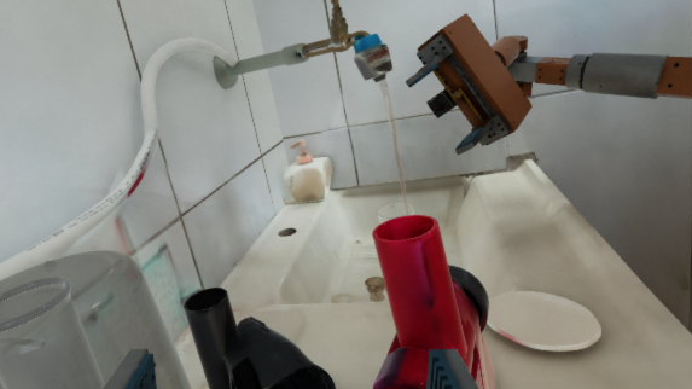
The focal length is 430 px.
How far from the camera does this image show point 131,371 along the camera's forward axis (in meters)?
0.124

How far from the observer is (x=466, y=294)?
30.6 centimetres

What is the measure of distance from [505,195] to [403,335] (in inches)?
23.50

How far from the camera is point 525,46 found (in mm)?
690

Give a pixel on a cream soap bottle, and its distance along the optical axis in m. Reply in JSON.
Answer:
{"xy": [314, 179], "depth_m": 0.867}

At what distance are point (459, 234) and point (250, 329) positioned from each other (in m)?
0.601

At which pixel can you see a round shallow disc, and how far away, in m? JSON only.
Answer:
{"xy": [510, 320], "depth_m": 0.436}

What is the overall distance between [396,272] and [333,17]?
0.421 m

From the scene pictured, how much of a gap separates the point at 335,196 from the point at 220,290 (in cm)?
63.4

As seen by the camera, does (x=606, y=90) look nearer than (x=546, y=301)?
No

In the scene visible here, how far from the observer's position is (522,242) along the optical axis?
0.609m

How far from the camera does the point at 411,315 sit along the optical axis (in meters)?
0.230

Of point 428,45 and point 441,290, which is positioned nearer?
point 441,290

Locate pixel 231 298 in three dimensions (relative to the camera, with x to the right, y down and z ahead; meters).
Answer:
(-0.157, 0.142, 0.576)

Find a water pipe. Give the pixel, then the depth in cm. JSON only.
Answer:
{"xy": [249, 64], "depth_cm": 63.3}

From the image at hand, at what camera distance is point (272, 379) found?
0.298 meters

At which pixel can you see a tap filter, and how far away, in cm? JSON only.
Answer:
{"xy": [371, 65], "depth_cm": 52.8}

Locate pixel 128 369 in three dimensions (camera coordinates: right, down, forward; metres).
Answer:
(-0.065, 0.052, 0.125)

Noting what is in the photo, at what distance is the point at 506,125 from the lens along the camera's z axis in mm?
547

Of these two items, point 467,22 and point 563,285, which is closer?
point 563,285

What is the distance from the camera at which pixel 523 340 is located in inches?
16.04
